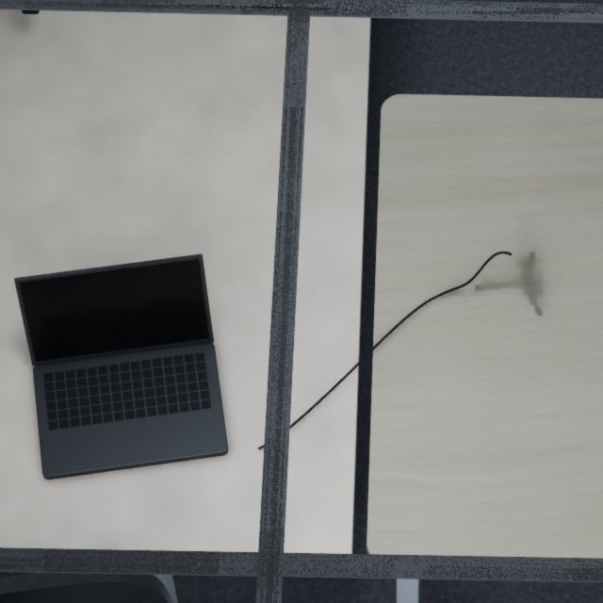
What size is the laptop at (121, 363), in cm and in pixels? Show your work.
Physical size: about 35.2 cm
Opposite edges: (108, 265), (135, 468)
Apparent size = sqrt((135 - 108)^2 + (468 - 265)^2) = 205 px
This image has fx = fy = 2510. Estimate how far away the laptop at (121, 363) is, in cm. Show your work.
Distance from the camera = focal length * physical size / apparent size = 2510 * 35.2 / 205 = 431.0 cm
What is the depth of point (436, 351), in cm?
445.7
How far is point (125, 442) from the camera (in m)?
4.335
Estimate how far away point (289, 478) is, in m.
4.326
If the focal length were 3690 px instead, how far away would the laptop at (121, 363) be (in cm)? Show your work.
Distance from the camera = focal length * physical size / apparent size = 3690 * 35.2 / 205 = 633.6 cm
